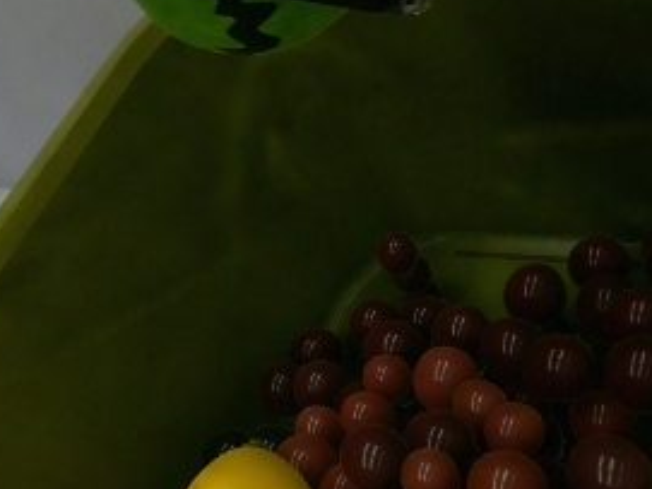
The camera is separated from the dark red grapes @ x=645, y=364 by 26.7 centimetres.
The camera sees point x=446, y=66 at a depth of 32.8 centimetres.
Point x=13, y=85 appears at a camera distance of 49.8 centimetres.
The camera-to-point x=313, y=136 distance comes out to 36.2 centimetres.
